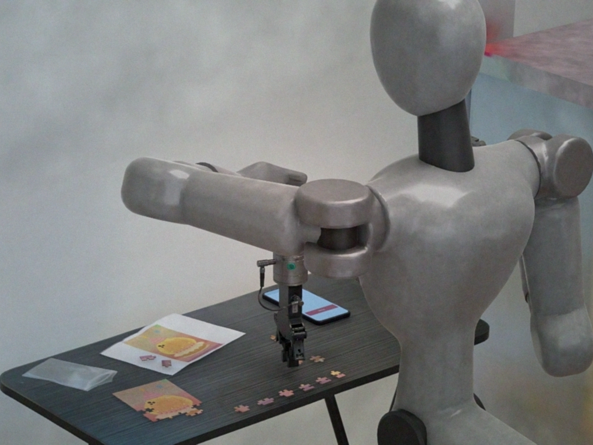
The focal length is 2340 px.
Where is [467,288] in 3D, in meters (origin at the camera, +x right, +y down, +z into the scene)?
(0.252, 0.098, 3.450)

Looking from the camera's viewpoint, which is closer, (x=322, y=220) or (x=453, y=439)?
(x=322, y=220)

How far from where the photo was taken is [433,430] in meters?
3.545

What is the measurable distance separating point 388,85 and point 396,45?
3.07 inches

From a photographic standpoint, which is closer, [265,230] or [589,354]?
[265,230]

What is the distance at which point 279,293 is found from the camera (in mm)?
3831

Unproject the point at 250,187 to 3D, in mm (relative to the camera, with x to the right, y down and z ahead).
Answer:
(-66, -51, 3388)

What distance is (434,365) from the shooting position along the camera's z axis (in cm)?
352.9

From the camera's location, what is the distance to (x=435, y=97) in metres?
3.391

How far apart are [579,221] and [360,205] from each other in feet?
1.575

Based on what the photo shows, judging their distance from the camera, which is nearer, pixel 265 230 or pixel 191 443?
pixel 265 230

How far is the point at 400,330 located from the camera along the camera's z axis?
3.499m

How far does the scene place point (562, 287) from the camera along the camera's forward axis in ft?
11.984

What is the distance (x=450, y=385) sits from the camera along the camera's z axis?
11.620ft

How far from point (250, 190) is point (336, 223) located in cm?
15.5

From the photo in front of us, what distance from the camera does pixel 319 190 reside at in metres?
3.334

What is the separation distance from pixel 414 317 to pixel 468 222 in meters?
0.175
